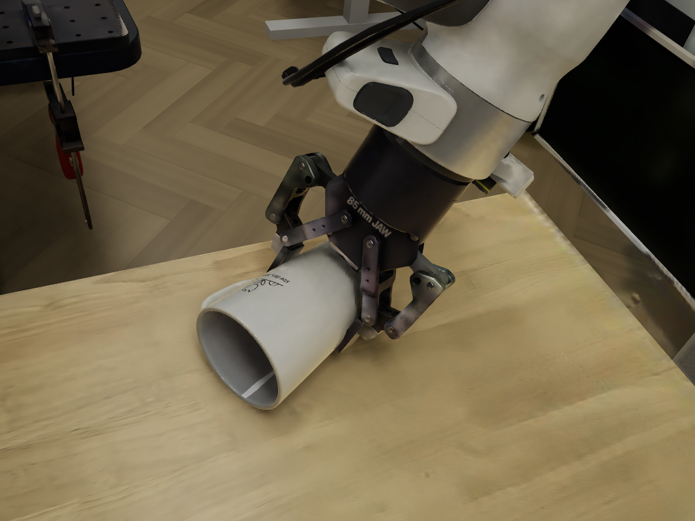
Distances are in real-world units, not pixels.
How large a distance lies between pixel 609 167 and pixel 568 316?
1303 millimetres

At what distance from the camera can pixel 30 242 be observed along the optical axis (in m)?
1.456

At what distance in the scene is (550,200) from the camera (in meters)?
1.766

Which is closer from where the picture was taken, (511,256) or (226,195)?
(511,256)

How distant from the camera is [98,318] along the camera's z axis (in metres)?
0.509

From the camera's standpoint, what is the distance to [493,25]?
1.111 feet

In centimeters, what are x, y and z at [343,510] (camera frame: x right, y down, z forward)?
(-0.2, 16.6, 42.2)

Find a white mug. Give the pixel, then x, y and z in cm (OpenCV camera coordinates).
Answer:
(244, 346), at (-7.9, 6.6, 49.2)

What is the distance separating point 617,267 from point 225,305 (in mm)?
1406

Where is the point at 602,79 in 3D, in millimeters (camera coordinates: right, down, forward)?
(682, -484, 1688)

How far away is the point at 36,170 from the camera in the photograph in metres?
1.623

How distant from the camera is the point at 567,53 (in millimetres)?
343

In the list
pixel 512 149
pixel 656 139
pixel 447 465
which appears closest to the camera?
pixel 447 465

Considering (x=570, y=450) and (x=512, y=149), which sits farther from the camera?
(x=512, y=149)

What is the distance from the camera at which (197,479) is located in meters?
0.427

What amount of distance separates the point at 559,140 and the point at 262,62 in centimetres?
98.0

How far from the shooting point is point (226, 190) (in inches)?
64.87

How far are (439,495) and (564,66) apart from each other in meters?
0.288
